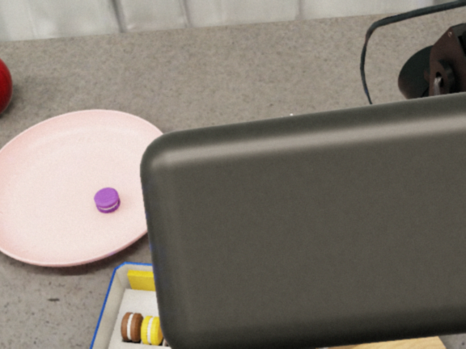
Input: narrower than 0.61 inches, the purple macaron at column 103, row 196? Write 1 for yes and 0 for no.
Output: 0
Input: What is the distance between the camera and the brown macaron at column 133, row 329?
Output: About 32.0 inches
Input: Checking: how far is the brown macaron at column 133, row 329 from the purple macaron at column 103, row 196?
Output: About 7.3 inches
